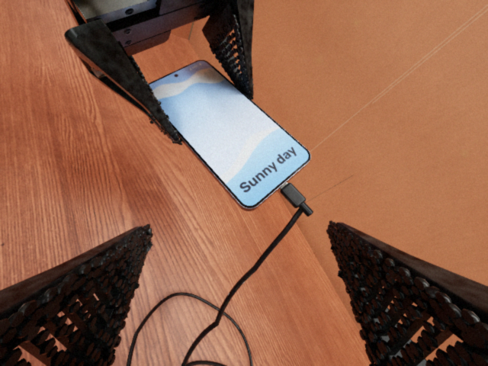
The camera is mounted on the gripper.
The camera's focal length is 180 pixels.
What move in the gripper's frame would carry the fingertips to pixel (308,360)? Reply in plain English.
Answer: In the tool frame, the offset from the fingertips to pixel (308,360) is 4.9 inches to the right, 15.2 inches down and 2.6 inches forward.
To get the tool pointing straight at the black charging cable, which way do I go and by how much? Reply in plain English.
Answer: You'd go 1.2 inches to the right and 1.6 inches down.
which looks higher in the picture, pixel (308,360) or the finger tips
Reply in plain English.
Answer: In the picture, the finger tips appear higher than pixel (308,360).
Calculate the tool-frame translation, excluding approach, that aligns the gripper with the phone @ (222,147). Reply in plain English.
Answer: To center the phone @ (222,147) on the tool axis, the gripper moves 0.6 inches to the left and 0.8 inches up.
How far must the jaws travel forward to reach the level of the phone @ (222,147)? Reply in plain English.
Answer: Roughly 3.1 inches.
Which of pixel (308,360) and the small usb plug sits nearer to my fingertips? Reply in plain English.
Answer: The small usb plug is nearer.
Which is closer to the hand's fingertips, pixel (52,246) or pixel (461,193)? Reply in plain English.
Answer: Closest is pixel (52,246).
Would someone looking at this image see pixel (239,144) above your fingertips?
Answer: Yes.
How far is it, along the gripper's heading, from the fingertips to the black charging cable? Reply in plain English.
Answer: Estimated 1.3 inches.
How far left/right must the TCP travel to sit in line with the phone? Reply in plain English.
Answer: 0.6 inches to the left, roughly.
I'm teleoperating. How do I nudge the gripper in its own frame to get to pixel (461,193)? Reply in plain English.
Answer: In the tool frame, the offset from the fingertips to pixel (461,193) is 13.1 inches to the right, 3.1 inches down and 6.2 inches forward.
